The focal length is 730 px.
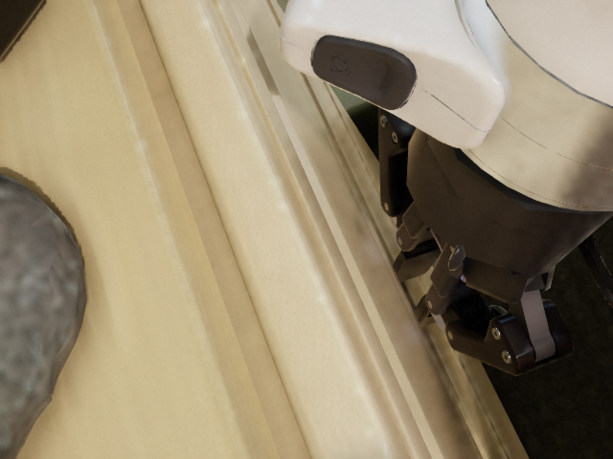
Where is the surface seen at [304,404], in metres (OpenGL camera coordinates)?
(-0.001, -0.042, -0.176)

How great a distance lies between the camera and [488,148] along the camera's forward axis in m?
0.202

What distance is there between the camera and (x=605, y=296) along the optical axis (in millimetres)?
278

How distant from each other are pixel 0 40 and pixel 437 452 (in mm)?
175

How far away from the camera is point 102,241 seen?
168 millimetres

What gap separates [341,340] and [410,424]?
0.044m

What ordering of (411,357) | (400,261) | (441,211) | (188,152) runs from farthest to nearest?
(400,261)
(411,357)
(441,211)
(188,152)

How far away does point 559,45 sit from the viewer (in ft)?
0.534

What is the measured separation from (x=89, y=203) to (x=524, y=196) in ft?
0.424

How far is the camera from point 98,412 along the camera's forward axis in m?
0.155

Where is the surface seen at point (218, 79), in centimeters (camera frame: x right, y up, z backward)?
(-2.6, 4.4, -21.3)

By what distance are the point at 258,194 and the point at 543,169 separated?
0.077 m

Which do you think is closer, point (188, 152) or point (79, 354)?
point (79, 354)

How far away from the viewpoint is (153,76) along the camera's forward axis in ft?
0.746

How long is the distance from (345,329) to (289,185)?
0.160 ft

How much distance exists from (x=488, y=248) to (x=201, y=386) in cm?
13.7

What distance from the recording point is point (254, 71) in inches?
10.10

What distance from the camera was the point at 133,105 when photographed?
0.182 meters

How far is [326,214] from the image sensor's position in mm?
266

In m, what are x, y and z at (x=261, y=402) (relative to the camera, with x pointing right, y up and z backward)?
(-0.012, -0.044, -0.184)

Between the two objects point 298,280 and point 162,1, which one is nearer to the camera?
point 298,280

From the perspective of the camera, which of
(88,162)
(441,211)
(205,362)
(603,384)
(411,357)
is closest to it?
(205,362)

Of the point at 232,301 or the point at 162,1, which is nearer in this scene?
the point at 232,301
